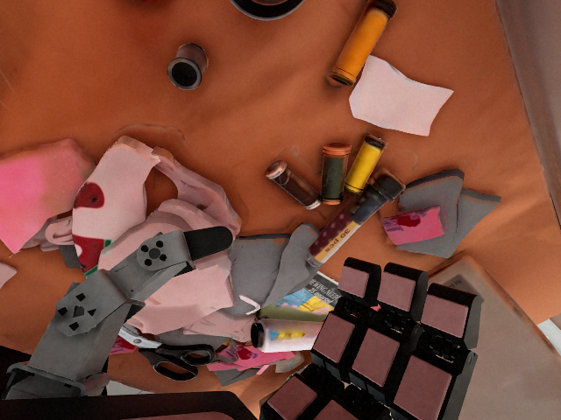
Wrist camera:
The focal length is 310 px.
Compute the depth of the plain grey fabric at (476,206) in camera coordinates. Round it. about 34 centimetres
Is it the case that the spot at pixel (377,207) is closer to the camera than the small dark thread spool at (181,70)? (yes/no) no
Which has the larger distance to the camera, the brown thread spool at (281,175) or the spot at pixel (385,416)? the brown thread spool at (281,175)
